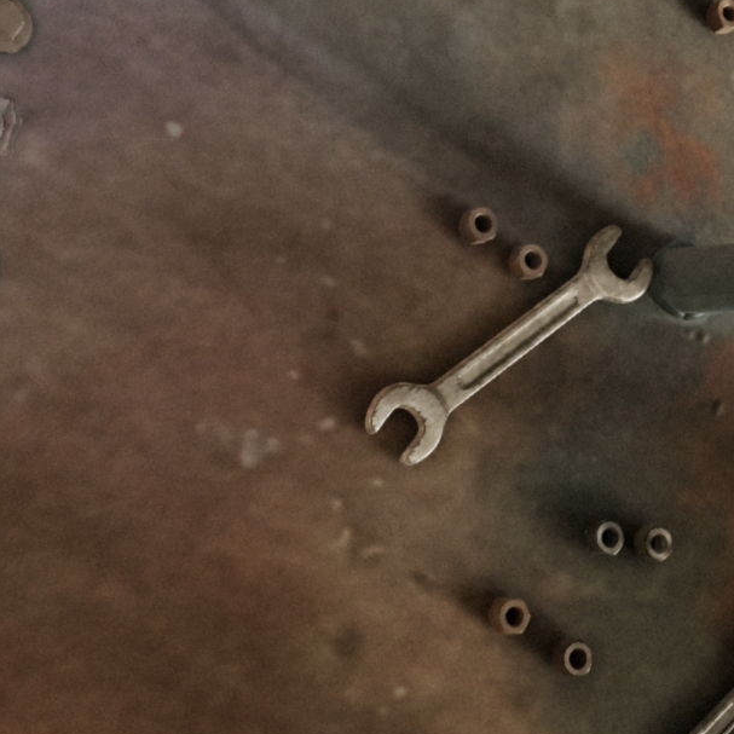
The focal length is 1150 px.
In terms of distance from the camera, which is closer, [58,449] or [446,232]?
[58,449]

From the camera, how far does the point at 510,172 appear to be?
1.684 ft

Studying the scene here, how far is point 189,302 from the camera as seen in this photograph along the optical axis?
17.69 inches

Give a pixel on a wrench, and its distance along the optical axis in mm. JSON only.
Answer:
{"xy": [595, 277], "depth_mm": 517}

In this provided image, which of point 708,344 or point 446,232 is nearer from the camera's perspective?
point 446,232

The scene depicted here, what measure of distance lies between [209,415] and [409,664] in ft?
0.429

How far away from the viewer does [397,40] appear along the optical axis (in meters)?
0.498

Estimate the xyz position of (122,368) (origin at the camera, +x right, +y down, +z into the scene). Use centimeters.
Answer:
(-9.3, 0.0, 43.6)

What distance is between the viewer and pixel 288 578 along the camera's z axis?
1.484 ft

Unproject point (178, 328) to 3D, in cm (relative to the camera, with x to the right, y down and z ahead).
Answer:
(-7.3, -1.5, 44.7)

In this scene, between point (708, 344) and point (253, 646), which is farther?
point (708, 344)

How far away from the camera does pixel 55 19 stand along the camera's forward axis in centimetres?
44.1

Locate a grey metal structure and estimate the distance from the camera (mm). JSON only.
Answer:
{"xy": [704, 282], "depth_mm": 519}

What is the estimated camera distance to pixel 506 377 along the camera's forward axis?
0.500m

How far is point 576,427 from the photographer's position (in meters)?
0.511

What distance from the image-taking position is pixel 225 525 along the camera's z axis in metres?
0.445

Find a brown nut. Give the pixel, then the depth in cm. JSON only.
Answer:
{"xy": [524, 614], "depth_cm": 48.0}

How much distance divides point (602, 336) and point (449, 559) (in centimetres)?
12.6

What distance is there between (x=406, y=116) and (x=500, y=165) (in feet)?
0.159

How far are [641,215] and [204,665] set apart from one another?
0.932 feet
